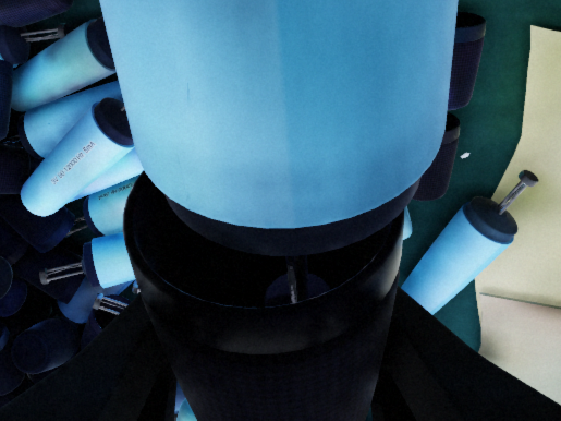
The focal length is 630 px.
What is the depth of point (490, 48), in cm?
36.5
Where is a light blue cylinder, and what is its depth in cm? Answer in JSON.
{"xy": [114, 264], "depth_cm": 43.5}
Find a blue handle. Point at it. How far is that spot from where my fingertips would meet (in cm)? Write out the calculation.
Where the fingertips would meet: pixel (270, 301), depth ≈ 11.5 cm
Blue handle: pixel (97, 149), depth ≈ 38.0 cm
Ahead = object depth - fingertip depth = 38.0 - 11.5 = 26.5 cm
Right of the fingertips ≈ -8.7 cm
Down from the fingertips ≈ -3.1 cm
Distance = √(ahead² + right² + down²) = √(26.5² + (-8.7)² + (-3.1)²) = 28.1 cm
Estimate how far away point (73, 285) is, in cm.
46.9
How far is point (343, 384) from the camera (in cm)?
8.2
